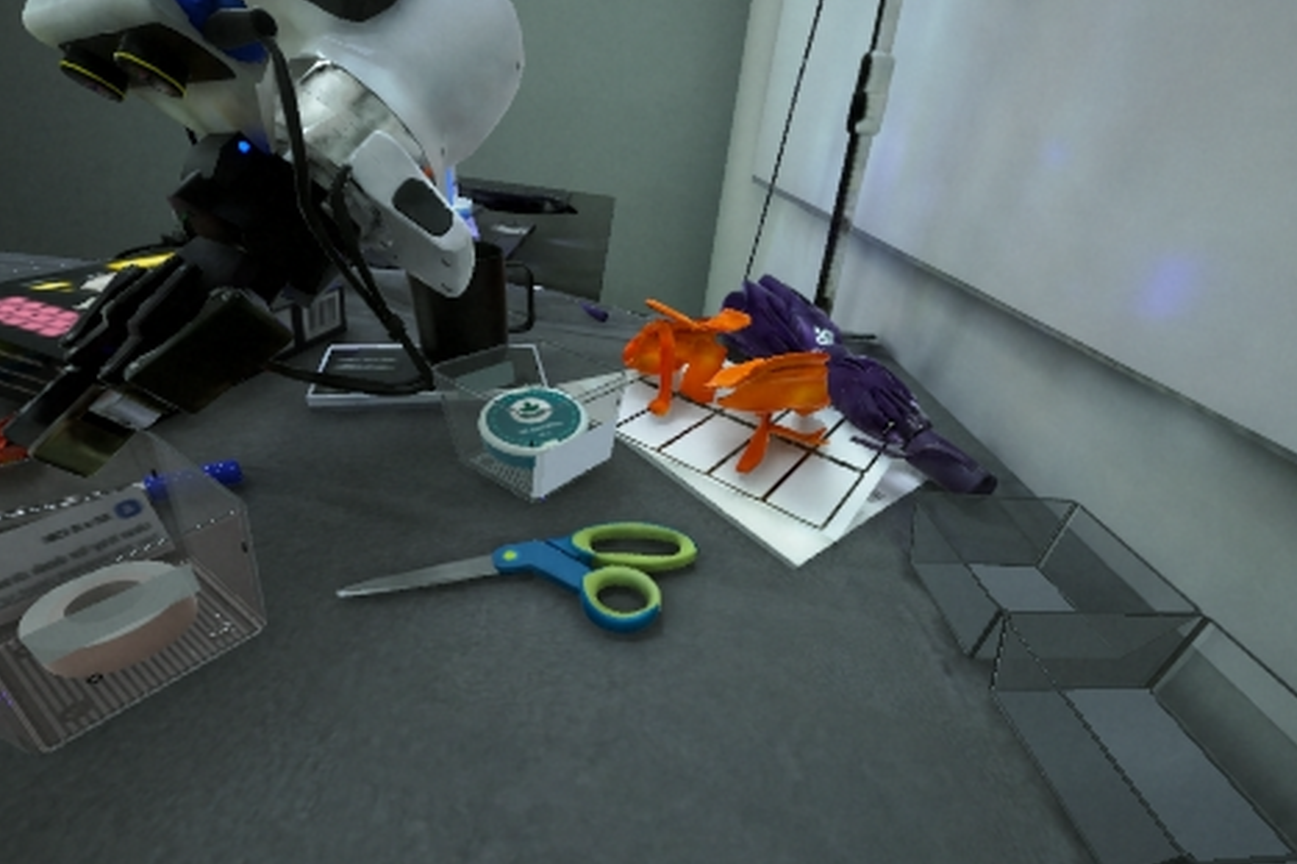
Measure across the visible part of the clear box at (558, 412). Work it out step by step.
Actual size: about 12.7 cm
Edges: (455, 442), (624, 394)
Size in pixels = sqrt((624 - 455)^2 + (442 - 394)^2) = 176 px
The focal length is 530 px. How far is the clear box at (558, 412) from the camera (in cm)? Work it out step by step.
Depth = focal length * actual size / size in pixels = 530 * 12.7 / 176 = 38.2 cm
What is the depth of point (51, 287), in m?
0.398
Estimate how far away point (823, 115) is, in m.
1.079
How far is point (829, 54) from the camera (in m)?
1.071
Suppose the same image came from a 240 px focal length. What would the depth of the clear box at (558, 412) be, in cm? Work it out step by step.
Depth = focal length * actual size / size in pixels = 240 * 12.7 / 176 = 17.3 cm
